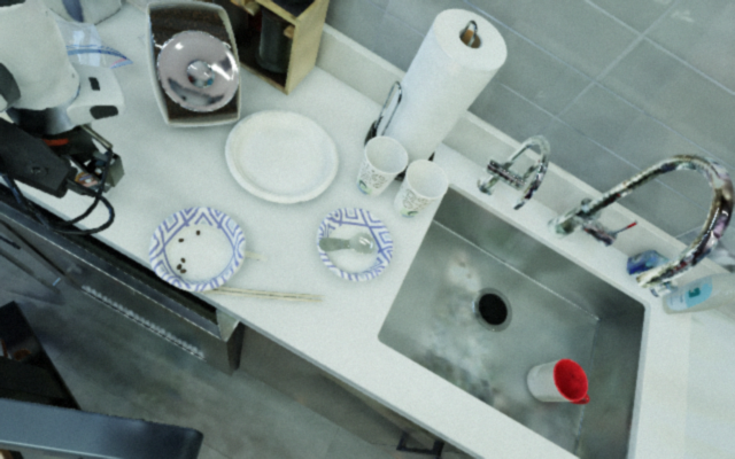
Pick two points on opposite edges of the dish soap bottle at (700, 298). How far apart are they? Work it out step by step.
Actual size ≈ 7.0 cm
Edge pixels: (696, 280), (703, 310)
Size in pixels = √((703 − 696)² + (310 − 280)²) = 31 px
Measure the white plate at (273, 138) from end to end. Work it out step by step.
Actual size ≈ 22.5 cm
Edge pixels: (226, 156), (338, 156)
Size in pixels = 338 − 226 = 112 px
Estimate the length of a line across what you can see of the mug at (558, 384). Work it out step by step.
Actual size ≈ 8.9 cm
Edge pixels: (558, 360), (558, 401)
Size in pixels = 401 − 360 = 41 px
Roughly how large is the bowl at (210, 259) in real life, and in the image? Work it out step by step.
Actual size ≈ 15.0 cm
Edge pixels: (197, 206), (197, 291)
Size in pixels = 291 − 206 = 85 px
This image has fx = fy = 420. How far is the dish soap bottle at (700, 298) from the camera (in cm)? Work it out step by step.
Distance = focal length × actual size / size in pixels = 420 × 7.0 / 31 = 94.8 cm
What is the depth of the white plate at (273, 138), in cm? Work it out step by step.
Distance = focal length × actual size / size in pixels = 420 × 22.5 / 112 = 84.4 cm
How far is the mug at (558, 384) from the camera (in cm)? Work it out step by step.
Distance = focal length × actual size / size in pixels = 420 × 8.9 / 41 = 91.2 cm
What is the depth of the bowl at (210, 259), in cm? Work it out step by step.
Distance = focal length × actual size / size in pixels = 420 × 15.0 / 85 = 74.1 cm
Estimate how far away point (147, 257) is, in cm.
71.6
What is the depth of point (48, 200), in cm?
70.9
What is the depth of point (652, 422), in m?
0.864
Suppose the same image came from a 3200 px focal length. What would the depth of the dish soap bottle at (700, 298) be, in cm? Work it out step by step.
Distance = focal length × actual size / size in pixels = 3200 × 7.0 / 31 = 722.6 cm
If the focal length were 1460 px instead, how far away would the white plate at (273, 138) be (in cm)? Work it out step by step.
Distance = focal length × actual size / size in pixels = 1460 × 22.5 / 112 = 293.3 cm
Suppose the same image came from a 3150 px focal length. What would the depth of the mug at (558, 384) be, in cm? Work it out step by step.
Distance = focal length × actual size / size in pixels = 3150 × 8.9 / 41 = 683.8 cm
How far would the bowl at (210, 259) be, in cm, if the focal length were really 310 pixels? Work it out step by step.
Distance = focal length × actual size / size in pixels = 310 × 15.0 / 85 = 54.7 cm
